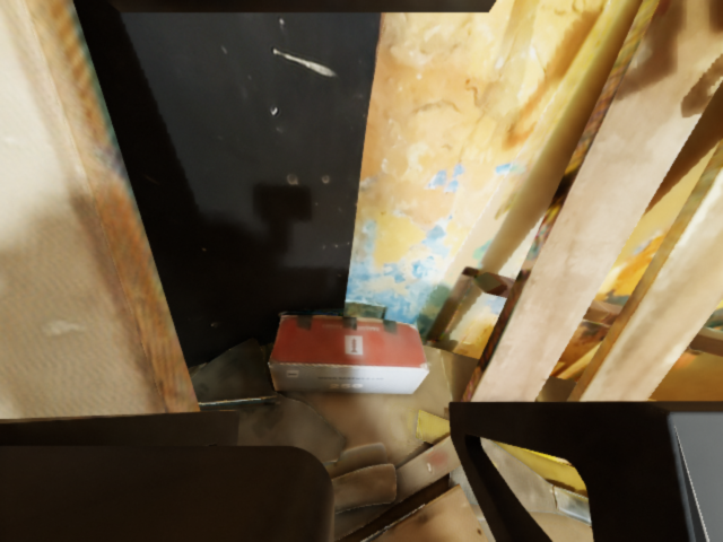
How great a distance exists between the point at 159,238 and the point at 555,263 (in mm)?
359

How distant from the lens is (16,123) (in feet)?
0.245

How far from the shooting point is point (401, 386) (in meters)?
0.293

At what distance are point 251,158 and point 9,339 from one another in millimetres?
163

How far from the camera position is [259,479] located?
0.074 feet

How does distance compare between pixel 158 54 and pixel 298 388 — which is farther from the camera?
pixel 298 388

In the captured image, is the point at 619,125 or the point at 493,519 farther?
the point at 619,125

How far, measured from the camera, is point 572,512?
0.227 meters

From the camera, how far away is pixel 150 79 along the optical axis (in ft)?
0.464

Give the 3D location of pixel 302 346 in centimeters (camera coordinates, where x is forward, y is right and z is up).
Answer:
(26.8, -6.9, -8.8)

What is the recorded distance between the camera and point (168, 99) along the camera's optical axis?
150mm

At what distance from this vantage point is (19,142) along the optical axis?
0.076 metres

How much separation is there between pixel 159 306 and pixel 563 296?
0.319 metres

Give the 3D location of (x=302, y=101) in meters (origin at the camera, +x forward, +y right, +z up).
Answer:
(0.181, -0.047, 0.134)

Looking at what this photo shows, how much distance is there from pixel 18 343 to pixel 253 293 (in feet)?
0.605

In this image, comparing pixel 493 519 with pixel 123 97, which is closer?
pixel 493 519

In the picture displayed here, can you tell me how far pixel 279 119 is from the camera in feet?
0.595
